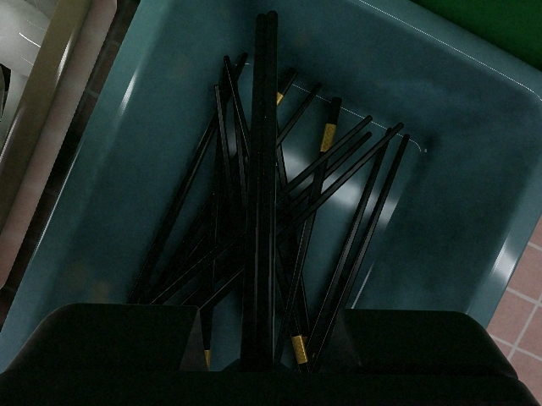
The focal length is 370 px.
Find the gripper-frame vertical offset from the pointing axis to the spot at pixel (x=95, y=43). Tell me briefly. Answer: Move the gripper 117 mm up.
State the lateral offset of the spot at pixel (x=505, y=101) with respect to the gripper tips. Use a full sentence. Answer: To be in line with the spot at pixel (x=505, y=101), the fingertips should slide 137 mm to the right.
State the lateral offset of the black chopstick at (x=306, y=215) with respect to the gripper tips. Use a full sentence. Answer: To be in line with the black chopstick at (x=306, y=215), the fingertips should slide 33 mm to the right.
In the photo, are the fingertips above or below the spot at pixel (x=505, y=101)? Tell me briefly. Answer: In the photo, the fingertips are below the spot at pixel (x=505, y=101).
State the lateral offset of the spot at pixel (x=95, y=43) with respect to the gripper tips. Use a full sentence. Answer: To be in line with the spot at pixel (x=95, y=43), the fingertips should slide 108 mm to the left.
